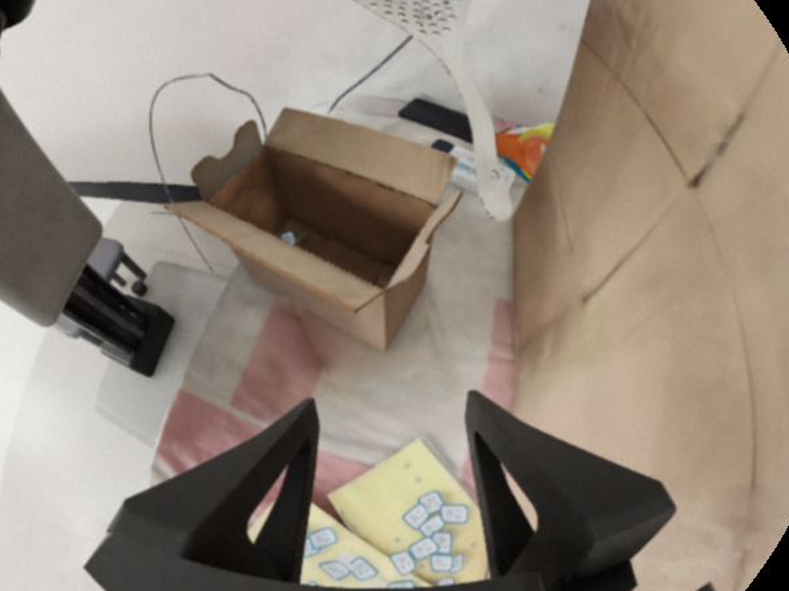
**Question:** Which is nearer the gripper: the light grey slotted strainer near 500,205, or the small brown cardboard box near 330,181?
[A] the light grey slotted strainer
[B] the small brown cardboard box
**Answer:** A

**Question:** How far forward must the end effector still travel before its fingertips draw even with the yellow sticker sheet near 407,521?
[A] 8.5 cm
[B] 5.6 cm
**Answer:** A

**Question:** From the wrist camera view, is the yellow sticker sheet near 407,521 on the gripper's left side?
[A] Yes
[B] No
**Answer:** B

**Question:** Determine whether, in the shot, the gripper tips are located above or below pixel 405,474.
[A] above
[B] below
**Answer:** A

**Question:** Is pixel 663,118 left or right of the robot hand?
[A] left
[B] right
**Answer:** B

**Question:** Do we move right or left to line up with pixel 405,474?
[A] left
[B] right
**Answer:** B

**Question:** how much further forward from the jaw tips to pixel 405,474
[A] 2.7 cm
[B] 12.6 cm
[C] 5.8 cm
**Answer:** B

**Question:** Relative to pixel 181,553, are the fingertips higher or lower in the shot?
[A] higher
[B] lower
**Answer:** A

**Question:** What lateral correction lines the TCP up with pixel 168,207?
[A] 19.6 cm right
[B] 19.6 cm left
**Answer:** B

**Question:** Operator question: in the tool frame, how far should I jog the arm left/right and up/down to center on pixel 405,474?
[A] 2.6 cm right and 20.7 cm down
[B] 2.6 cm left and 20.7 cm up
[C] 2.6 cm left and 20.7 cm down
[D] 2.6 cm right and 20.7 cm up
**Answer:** A

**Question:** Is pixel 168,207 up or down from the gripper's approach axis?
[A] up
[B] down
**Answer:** A

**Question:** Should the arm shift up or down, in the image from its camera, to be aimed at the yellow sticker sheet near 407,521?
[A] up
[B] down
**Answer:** B

